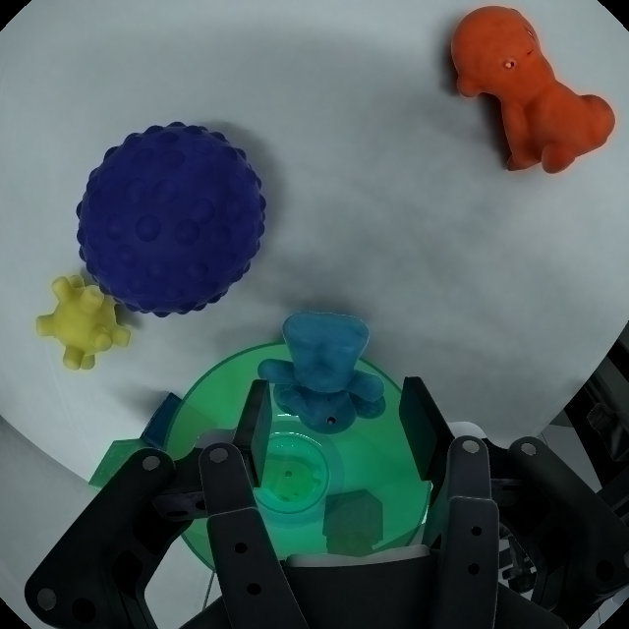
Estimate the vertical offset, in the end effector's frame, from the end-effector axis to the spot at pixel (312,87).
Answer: 13.6 centimeters up
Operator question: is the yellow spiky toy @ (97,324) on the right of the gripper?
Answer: nope
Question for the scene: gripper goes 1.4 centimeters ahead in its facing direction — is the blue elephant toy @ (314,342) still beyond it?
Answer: yep
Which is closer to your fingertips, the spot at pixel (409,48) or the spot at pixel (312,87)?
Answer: the spot at pixel (312,87)
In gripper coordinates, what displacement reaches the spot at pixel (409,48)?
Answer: 3.7 centimeters right; 16.1 centimeters up; 3.7 centimeters forward
